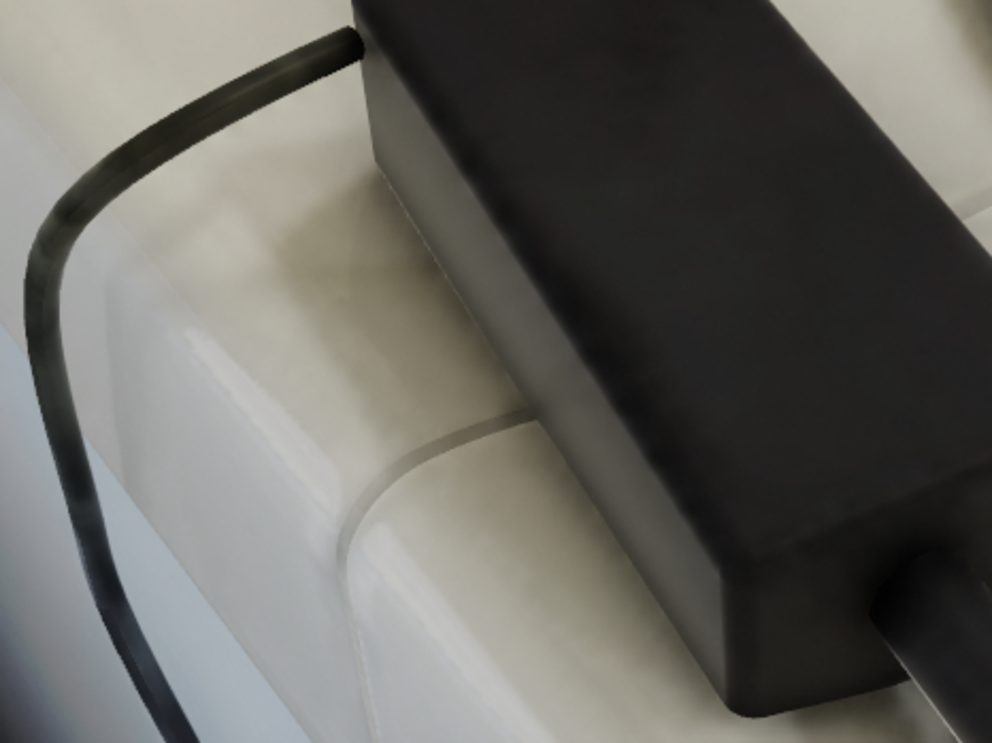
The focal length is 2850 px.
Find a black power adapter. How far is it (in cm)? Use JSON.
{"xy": [792, 443], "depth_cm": 29.0}
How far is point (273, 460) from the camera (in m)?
0.34
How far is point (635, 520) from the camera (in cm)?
30.5
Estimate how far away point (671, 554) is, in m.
0.30
